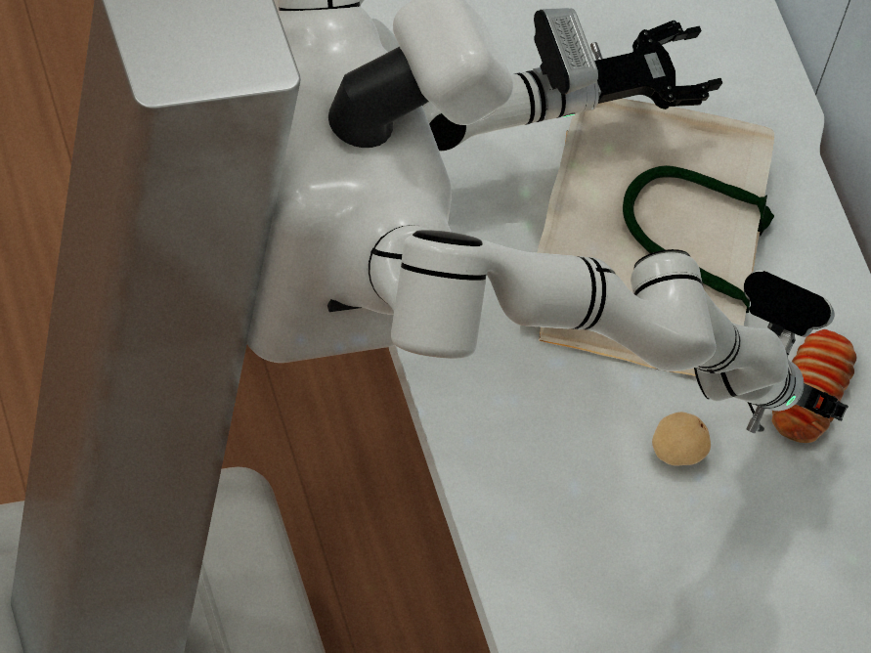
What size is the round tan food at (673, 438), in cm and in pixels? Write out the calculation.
Physical size: about 6.2 cm
Endpoints: (652, 438), (709, 438)
Size in the image = 709 - 652 = 57 px
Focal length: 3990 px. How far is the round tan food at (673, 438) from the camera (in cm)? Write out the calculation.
Distance = focal length * physical size / size in the image = 3990 * 6.2 / 57 = 434.0 cm
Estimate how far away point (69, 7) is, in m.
5.544
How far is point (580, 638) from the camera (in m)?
4.171
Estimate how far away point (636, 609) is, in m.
4.208
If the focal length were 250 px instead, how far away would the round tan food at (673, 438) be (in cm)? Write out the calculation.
Distance = focal length * physical size / size in the image = 250 * 6.2 / 57 = 27.2 cm
